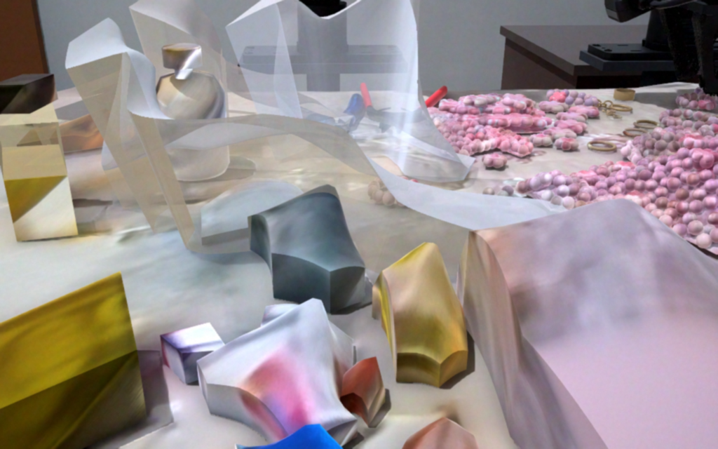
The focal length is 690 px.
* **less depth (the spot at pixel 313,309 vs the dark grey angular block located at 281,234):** The spot at pixel 313,309.
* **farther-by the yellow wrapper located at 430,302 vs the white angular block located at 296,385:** 43 mm.
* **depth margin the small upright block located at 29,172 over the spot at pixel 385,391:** 117 mm.
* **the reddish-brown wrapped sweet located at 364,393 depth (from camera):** 256 mm.
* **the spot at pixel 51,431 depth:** 232 mm.
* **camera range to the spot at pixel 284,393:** 245 mm.
